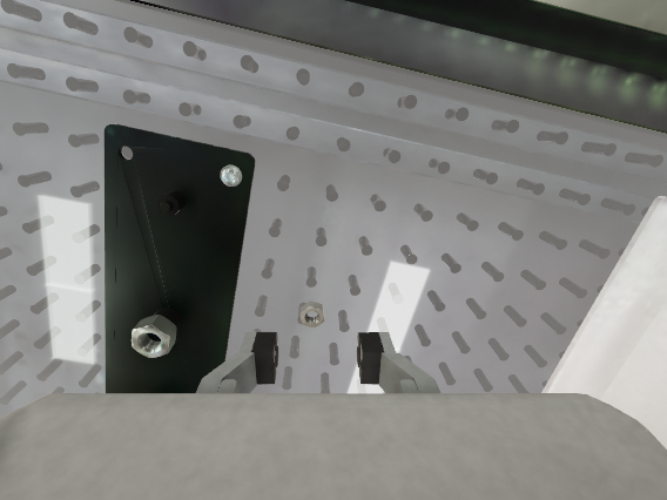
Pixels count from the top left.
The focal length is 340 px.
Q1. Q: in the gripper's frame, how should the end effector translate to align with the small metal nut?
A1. That's 0.4 cm to the left and 0.6 cm up.

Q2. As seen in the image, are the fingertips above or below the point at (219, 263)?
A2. The fingertips appear below the point at (219, 263) in the image.

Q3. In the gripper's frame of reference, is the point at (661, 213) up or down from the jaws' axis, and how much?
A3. The up/down offset of the point at (661, 213) from the tool axis, in the tool frame, is 5.9 cm up.

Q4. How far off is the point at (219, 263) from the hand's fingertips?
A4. Roughly 6.6 cm.

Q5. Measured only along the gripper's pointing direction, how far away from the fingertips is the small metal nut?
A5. 2.1 cm in the pointing direction.

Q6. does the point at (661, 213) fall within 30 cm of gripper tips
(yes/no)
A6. Yes.

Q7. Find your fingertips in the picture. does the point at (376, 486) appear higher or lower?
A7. The point at (376, 486) is lower in the picture.

